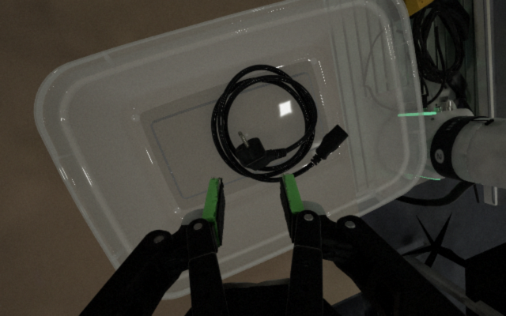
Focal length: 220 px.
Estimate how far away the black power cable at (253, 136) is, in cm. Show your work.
Real size ≈ 14.8 cm
Opposite edges: (230, 168), (295, 81)
Apparent size = √((295 - 230)² + (168 - 81)²) = 109 px
Depth = focal length × real size / apparent size = 220 × 14.8 / 109 = 29.9 cm
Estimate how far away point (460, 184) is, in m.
0.506
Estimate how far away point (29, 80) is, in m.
0.253
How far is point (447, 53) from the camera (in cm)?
54.6
